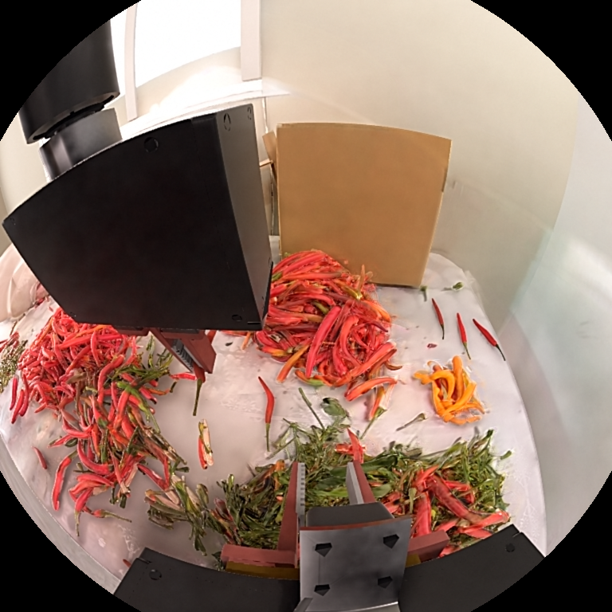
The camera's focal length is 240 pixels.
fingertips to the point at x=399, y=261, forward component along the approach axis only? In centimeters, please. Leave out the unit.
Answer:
27
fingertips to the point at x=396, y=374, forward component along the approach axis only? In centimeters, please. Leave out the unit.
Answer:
16
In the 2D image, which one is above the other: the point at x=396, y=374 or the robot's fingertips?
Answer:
the point at x=396, y=374
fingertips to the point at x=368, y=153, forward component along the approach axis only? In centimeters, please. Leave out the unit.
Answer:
17
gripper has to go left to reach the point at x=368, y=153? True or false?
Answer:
false
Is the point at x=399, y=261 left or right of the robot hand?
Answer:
right
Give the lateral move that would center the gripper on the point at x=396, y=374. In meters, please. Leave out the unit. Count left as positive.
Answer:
-0.10
